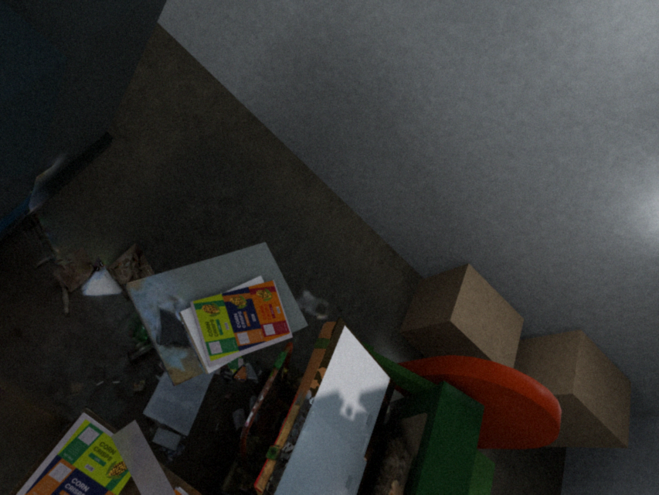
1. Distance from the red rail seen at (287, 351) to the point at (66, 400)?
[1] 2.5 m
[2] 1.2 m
[2]
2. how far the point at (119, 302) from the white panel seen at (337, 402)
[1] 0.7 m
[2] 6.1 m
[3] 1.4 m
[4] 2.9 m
[3]
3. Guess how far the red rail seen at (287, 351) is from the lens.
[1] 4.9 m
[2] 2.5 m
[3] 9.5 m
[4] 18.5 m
[2]
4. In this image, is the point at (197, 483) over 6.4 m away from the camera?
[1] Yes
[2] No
[2]
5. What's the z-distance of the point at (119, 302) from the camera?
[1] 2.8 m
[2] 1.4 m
[1]
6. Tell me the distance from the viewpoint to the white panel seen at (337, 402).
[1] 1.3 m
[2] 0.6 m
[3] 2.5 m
[3]
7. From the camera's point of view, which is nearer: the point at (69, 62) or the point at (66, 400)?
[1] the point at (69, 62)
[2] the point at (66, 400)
[1]
